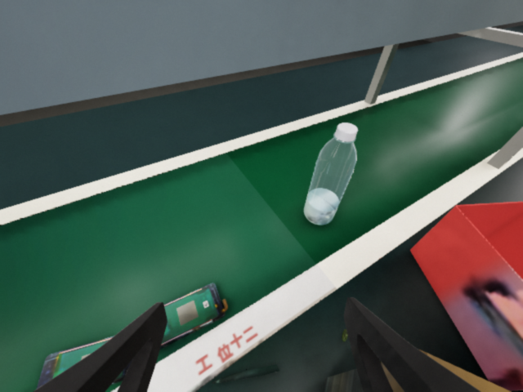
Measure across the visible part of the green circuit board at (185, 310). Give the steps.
True size ≈ 5.8 cm
Edges: (179, 297), (196, 331)
Apparent size = √((196 - 179)² + (331 - 297)²) = 38 px
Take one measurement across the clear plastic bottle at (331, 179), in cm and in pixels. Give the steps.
True size ≈ 6.2 cm
Edges: (313, 174), (347, 184)
Apparent size = √((347 - 313)² + (184 - 174)²) = 35 px
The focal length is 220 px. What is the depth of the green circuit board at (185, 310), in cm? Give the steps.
Depth = focal length × true size / apparent size = 220 × 5.8 / 38 = 33.6 cm
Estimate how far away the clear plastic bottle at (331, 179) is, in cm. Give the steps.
Depth = focal length × true size / apparent size = 220 × 6.2 / 35 = 39.0 cm
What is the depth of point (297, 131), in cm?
72.1
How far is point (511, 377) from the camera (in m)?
0.273
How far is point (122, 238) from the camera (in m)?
0.438
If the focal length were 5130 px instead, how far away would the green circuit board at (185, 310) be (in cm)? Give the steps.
Depth = focal length × true size / apparent size = 5130 × 5.8 / 38 = 783.0 cm
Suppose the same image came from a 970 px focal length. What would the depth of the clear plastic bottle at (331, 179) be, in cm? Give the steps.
Depth = focal length × true size / apparent size = 970 × 6.2 / 35 = 171.8 cm
